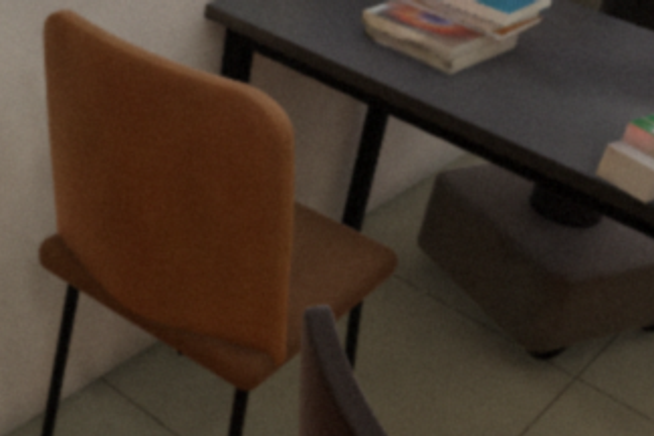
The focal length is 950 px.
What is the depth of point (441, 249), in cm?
229.8
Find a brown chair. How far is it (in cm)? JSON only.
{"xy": [158, 243], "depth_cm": 127.1}
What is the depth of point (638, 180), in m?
1.258
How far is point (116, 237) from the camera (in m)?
1.323
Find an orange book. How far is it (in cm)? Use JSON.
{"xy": [519, 27], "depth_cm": 156.7}
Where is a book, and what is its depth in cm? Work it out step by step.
Position in the image: (449, 37)
Edges: (365, 8), (473, 50)
Apparent size = sqrt((473 - 365)^2 + (50 - 8)^2) = 116 px
Real size: about 19.1 cm
Distance from the camera = focal length * real size / apparent size = 950 * 19.1 / 116 = 156.4 cm
